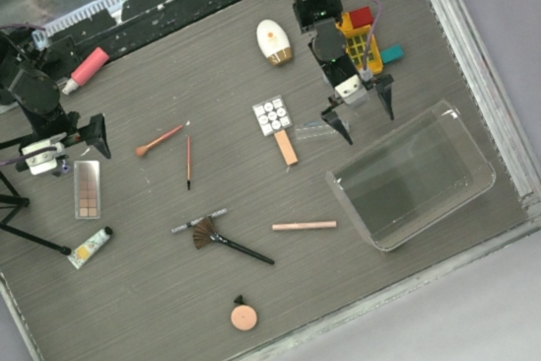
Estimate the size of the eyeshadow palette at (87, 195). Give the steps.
True size ~ 12.5 cm
Edges: (87, 161), (87, 218)
Size in pixels = 218 - 161 = 57 px
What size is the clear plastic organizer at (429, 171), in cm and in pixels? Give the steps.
True size ~ 26.9 cm
Edges: (349, 216), (474, 138)
Size in pixels = sqrt((474 - 349)**2 + (216 - 138)**2) = 147 px
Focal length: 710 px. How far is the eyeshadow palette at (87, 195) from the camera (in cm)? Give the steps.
Distance from the camera = focal length * true size / size in pixels = 710 * 12.5 / 57 = 155.7 cm
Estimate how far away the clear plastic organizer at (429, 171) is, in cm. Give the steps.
Distance from the camera = focal length * true size / size in pixels = 710 * 26.9 / 147 = 129.9 cm
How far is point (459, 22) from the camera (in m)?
1.594
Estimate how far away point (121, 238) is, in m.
1.561
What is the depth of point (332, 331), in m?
1.564
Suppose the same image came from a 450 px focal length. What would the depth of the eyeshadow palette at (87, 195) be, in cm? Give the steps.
Distance from the camera = focal length * true size / size in pixels = 450 * 12.5 / 57 = 98.7 cm
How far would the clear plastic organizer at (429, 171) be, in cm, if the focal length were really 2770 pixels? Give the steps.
Distance from the camera = focal length * true size / size in pixels = 2770 * 26.9 / 147 = 506.9 cm
